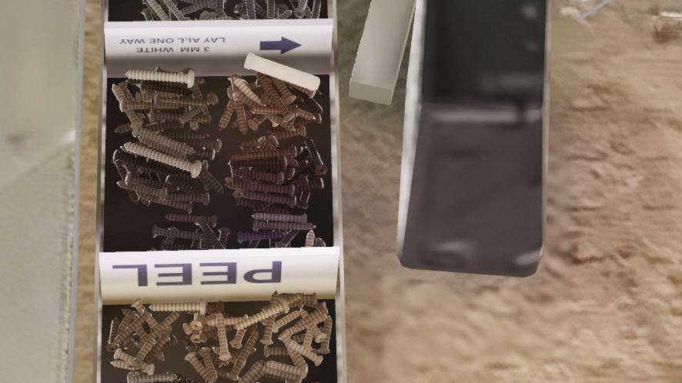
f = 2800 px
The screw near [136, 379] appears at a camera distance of 1115 millimeters.
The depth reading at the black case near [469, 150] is 1078 millimeters.
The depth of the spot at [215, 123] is 1197 millimeters.
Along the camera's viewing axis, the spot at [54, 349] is 1094 millimeters out.
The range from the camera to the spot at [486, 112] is 1056 millimeters.
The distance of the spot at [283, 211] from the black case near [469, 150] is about 123 millimeters.
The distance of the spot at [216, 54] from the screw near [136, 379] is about 158 millimeters.
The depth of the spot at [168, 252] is 1121 millimeters.
